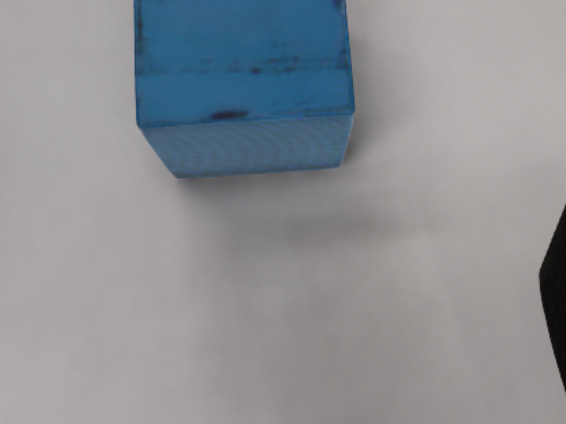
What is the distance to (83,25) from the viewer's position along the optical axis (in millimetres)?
210

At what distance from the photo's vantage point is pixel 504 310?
19.1cm

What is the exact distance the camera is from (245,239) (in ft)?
0.643

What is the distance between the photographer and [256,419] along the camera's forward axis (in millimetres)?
186

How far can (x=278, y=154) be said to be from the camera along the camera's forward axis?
180mm

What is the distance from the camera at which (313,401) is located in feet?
0.613

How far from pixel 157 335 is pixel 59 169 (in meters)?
0.058

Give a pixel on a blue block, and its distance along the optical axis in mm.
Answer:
[271,63], 153 mm

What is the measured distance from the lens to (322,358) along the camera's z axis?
0.189m

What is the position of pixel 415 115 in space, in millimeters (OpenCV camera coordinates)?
(40, -29, 202)

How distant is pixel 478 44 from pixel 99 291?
137mm

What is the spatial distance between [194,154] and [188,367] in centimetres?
6.1

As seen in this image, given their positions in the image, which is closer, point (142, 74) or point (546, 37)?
point (142, 74)

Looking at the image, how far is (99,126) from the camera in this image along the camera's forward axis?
20.3 cm

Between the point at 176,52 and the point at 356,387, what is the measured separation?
10.3 cm

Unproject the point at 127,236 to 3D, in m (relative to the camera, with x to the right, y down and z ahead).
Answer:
(-0.046, 0.007, 0.197)
